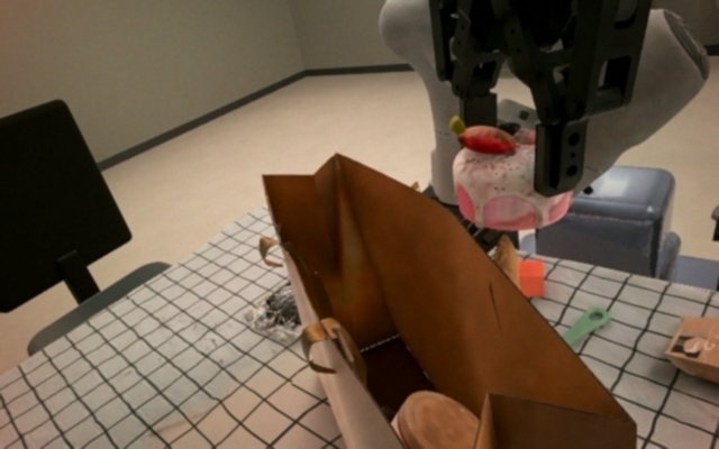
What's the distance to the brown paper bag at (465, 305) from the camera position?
approximately 38.7 centimeters
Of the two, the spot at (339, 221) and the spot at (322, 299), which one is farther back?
the spot at (339, 221)
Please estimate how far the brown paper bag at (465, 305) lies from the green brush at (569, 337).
approximately 28.2 centimeters
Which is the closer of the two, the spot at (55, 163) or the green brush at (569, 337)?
the green brush at (569, 337)
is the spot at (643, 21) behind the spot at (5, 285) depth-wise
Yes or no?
no
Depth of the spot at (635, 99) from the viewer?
approximately 42.7 centimeters
